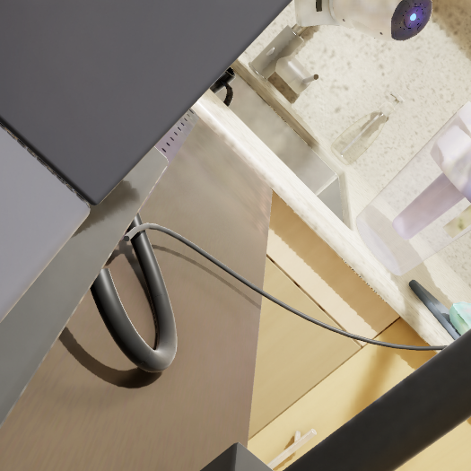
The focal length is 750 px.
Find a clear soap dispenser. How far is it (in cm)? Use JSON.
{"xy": [354, 148], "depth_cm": 155.6}
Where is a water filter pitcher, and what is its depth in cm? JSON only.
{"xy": [412, 200], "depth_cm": 112.8}
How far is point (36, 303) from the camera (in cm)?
25.9
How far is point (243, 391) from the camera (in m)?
0.54
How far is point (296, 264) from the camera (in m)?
1.13
